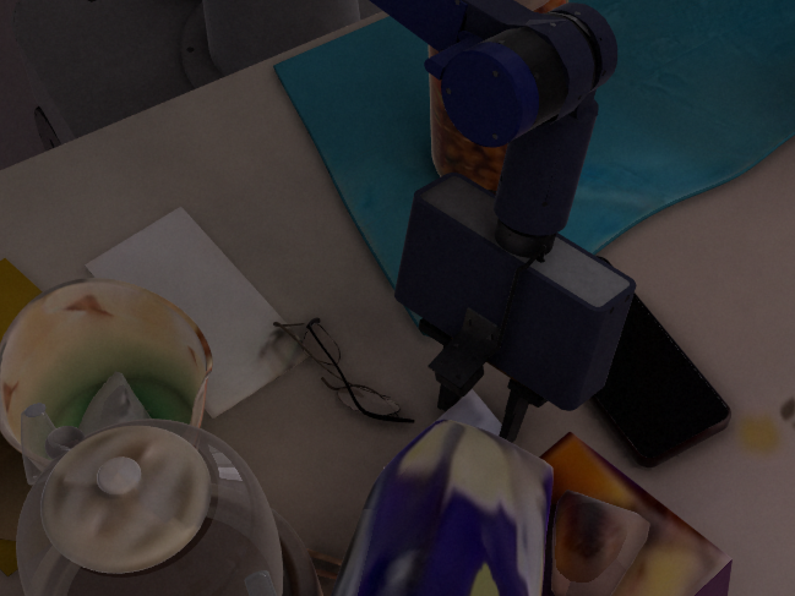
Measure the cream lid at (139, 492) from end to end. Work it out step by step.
True size ≈ 8.6 cm
Edge pixels: (48, 538), (204, 460)
Size in pixels = √((204 - 48)² + (538 - 460)²) = 174 px
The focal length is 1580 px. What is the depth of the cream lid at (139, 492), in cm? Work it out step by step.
Distance = focal length × true size / size in pixels = 1580 × 8.6 / 174 = 78.1 cm
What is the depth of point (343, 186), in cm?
122.0
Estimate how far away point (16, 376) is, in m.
1.047
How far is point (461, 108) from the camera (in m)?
0.845
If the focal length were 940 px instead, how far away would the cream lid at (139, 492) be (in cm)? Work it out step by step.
Distance = focal length × true size / size in pixels = 940 × 8.6 / 174 = 46.5 cm
